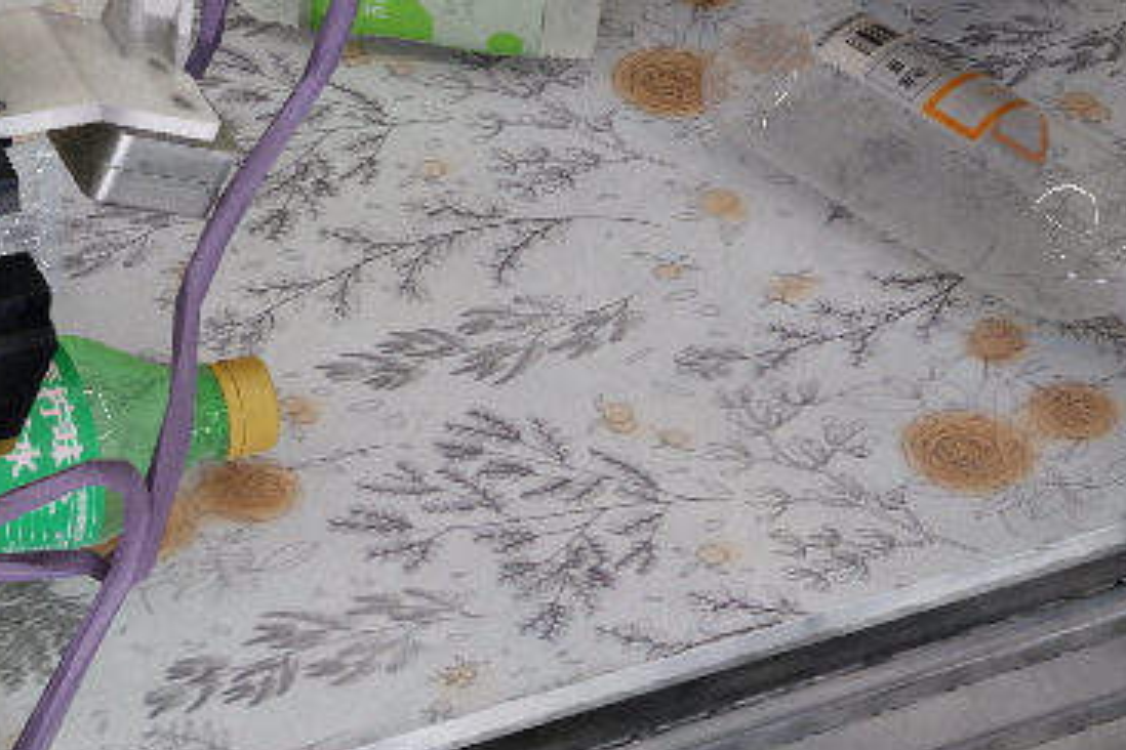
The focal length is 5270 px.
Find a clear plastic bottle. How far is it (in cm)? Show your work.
Pixel: (822, 87)
Endpoints: (890, 236), (986, 77)
Span in the image = √((986 − 890)² + (236 − 77)²) = 186 px
True span ≈ 5.8 cm
Distance = focal length × true span ÷ span in the image = 5270 × 5.8 ÷ 186 = 164.3 cm
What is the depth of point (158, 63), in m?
1.473
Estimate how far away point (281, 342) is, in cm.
164.9
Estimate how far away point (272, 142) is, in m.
1.272
